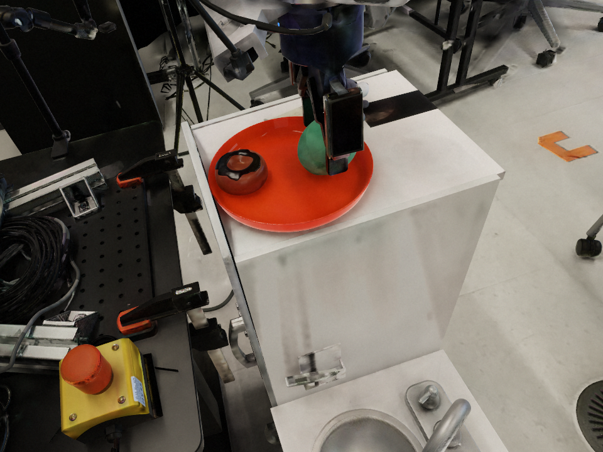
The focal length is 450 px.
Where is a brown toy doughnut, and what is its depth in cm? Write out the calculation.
Location: (252, 167)
Edges: (215, 178), (266, 166)
Size in the image = √((266 − 215)² + (178 − 166)²) = 52 px
Real size ≈ 5.9 cm
Distance = focal length × real size ÷ size in the image = 450 × 5.9 ÷ 52 = 51.1 cm
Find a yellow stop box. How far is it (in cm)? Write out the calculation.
Location: (97, 403)
Edges: (60, 399), (158, 384)
Size in the image = √((158 − 60)² + (399 − 384)²) = 99 px
Real size ≈ 9.8 cm
Distance = focal length × real size ÷ size in the image = 450 × 9.8 ÷ 99 = 44.5 cm
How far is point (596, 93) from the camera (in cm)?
177.5
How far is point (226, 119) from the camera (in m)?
0.612
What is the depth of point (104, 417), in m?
0.420
